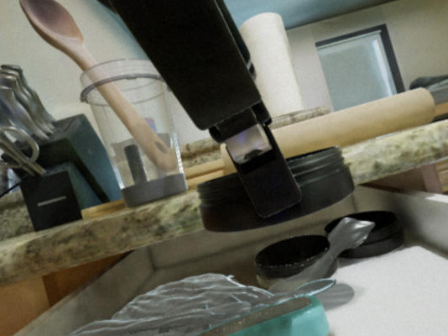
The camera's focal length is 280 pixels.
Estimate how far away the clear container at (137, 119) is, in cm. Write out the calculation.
Real size ≈ 8.1 cm
Edge pixels: (103, 141), (172, 117)
Size in pixels = √((172 − 103)² + (141 − 117)²) = 73 px
Depth = focal length × real size / size in pixels = 280 × 8.1 / 73 = 31.1 cm
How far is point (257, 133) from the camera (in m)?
0.116
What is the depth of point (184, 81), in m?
0.095
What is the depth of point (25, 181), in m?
0.539
